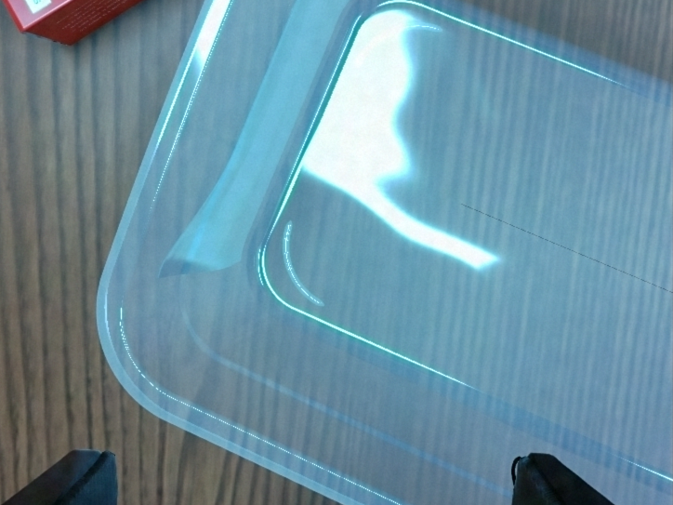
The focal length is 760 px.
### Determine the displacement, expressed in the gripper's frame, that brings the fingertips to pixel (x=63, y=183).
3.4 inches left, 1.1 inches down and 6.7 inches forward

